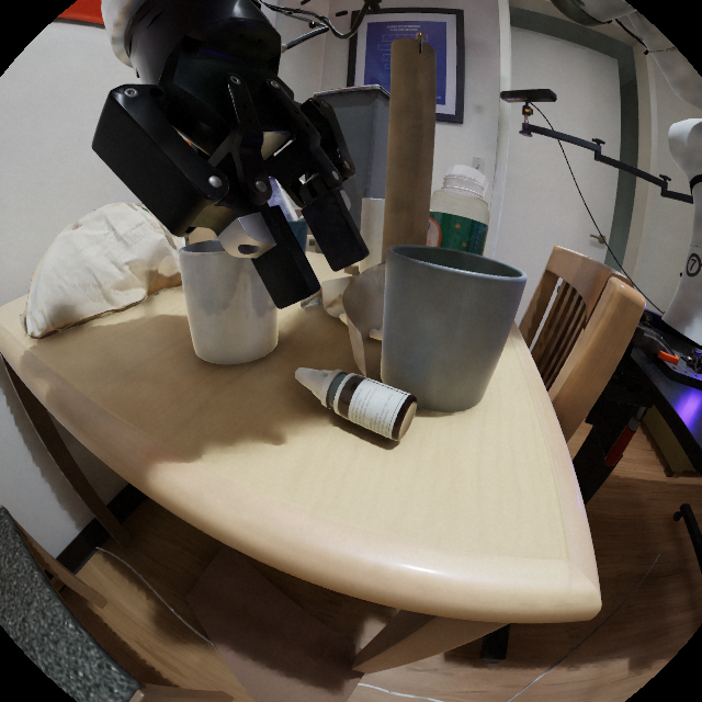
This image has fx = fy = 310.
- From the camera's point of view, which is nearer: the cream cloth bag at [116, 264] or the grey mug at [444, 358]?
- Of the cream cloth bag at [116, 264] and the grey mug at [444, 358], the shallower in depth is the grey mug.
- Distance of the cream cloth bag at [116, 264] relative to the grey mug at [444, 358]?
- Measured point to point, the grey mug at [444, 358] and the cream cloth bag at [116, 264] are 38.5 cm apart.
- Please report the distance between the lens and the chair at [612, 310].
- The distance from the camera to the chair at [612, 310] is 16.1 cm.
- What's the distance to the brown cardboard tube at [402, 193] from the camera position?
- The picture puts the brown cardboard tube at [402, 193] at a depth of 24.6 cm.
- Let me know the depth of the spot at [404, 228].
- The distance from the camera to the spot at [404, 228] comes out to 26.0 cm.
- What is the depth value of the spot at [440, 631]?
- The distance from the camera to the spot at [440, 631] is 13.3 cm.
